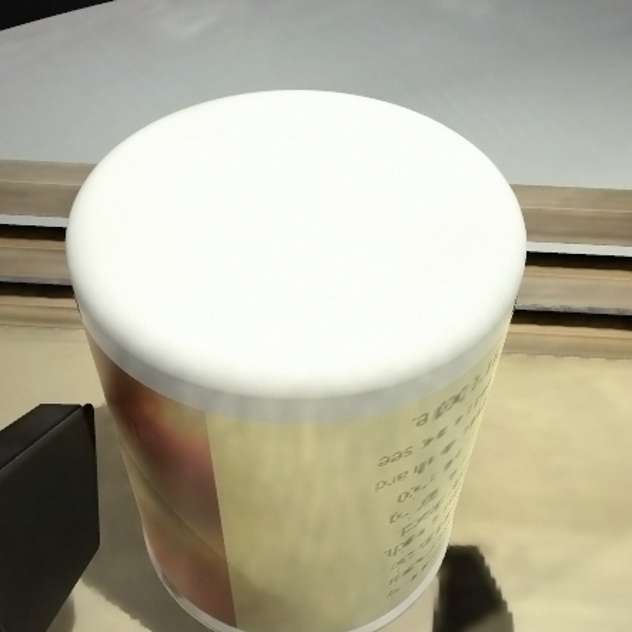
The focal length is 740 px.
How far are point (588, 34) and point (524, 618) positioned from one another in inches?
11.23

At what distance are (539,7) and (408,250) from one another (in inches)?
13.03

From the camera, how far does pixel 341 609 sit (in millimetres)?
108

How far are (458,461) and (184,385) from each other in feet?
0.136

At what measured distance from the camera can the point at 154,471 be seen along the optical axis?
0.092 meters

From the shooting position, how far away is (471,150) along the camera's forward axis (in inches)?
3.74

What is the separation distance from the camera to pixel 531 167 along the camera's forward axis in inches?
10.44

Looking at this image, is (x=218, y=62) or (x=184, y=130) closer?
(x=184, y=130)

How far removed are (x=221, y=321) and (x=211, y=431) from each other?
1.3 cm

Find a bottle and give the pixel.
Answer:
(351,335)

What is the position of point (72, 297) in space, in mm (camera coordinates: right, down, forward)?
(-65, -5, 197)

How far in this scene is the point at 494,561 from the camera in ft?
0.514

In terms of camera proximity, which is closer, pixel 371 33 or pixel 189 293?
pixel 189 293

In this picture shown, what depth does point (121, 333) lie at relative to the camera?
75 mm

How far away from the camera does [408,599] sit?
12.0cm

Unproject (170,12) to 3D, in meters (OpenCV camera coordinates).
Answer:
(-0.070, -0.146, 0.353)

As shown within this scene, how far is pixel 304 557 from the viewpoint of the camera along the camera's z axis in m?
0.095

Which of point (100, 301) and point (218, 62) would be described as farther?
point (218, 62)
